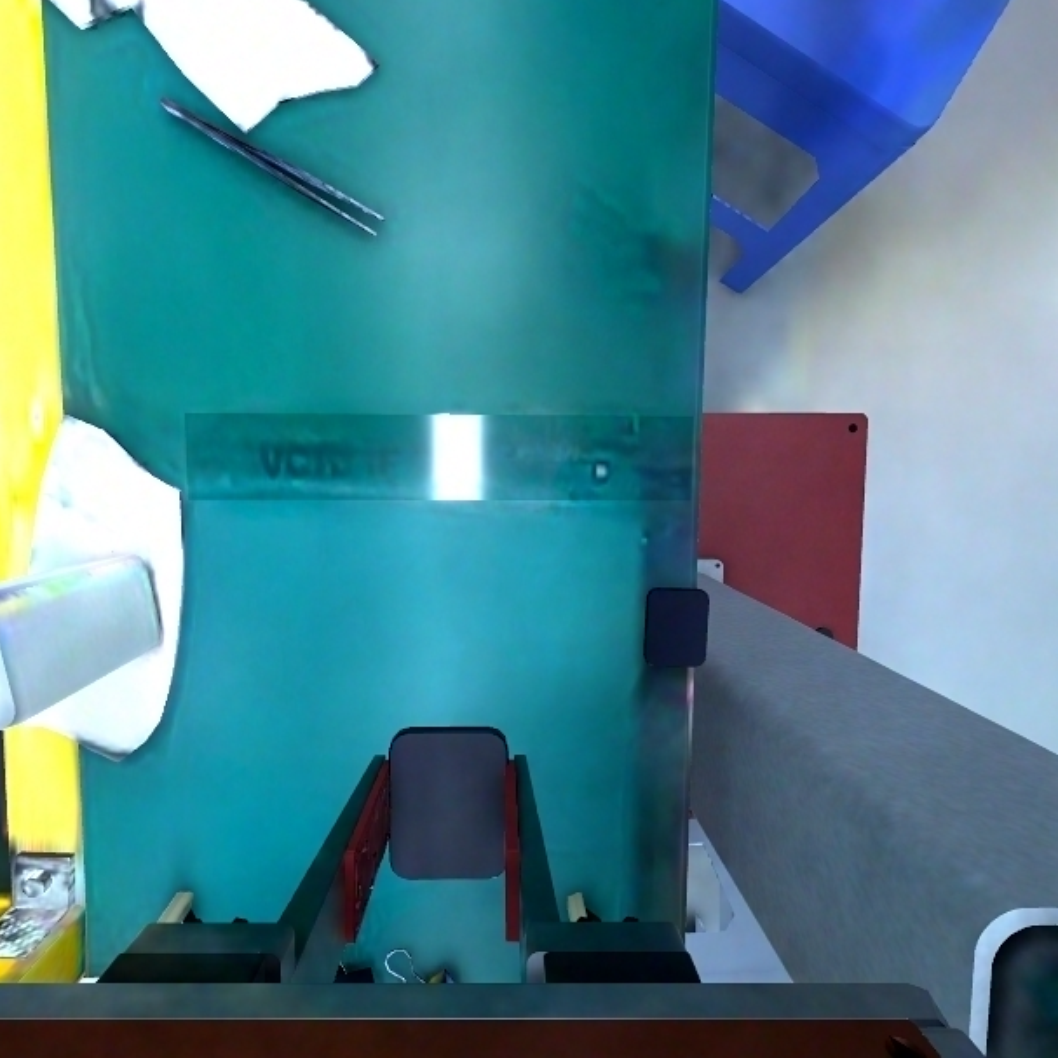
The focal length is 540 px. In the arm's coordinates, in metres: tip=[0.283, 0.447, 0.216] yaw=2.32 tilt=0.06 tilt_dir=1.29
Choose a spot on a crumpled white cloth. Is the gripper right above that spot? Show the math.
Crumpled white cloth: at (239, 6)
Going straight down, the gripper lands at: (466, 639)
Error right in the picture ~ -0.114 m
Error up in the picture ~ 0.328 m
Picture right, in the arm's axes = (cos(yaw), sin(yaw)) = (cos(2.32), sin(2.32)) = (-0.681, 0.732)
Picture up, in the arm's axes = (-sin(yaw), cos(yaw)) = (-0.732, -0.681)
Move = error right * picture right + error up * picture up = -0.114 * (-0.681, 0.732) + 0.328 * (-0.732, -0.681) = (-0.162, -0.307) m
New position = tip + move = (0.283, 0.447) + (-0.162, -0.307) = (0.121, 0.140) m
Distance to move = sqrt((-0.162)**2 + (-0.307)**2) = 0.347 m
Lined up (within 0.02 m)? 0.347 >= 0.02, so no
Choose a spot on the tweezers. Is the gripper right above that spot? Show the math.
Tweezers: at (227, 138)
Going straight down, the gripper lands at: (466, 639)
Error right in the picture ~ -0.124 m
Error up in the picture ~ 0.267 m
Picture right, in the arm's axes = (cos(yaw), sin(yaw)) = (cos(2.32), sin(2.32)) = (-0.681, 0.732)
Picture up, in the arm's axes = (-sin(yaw), cos(yaw)) = (-0.732, -0.681)
Move = error right * picture right + error up * picture up = -0.124 * (-0.681, 0.732) + 0.267 * (-0.732, -0.681) = (-0.111, -0.273) m
New position = tip + move = (0.283, 0.447) + (-0.111, -0.273) = (0.172, 0.174) m
Distance to move = sqrt((-0.111)**2 + (-0.273)**2) = 0.295 m
Lined up (within 0.02 m)? 0.295 >= 0.02, so no
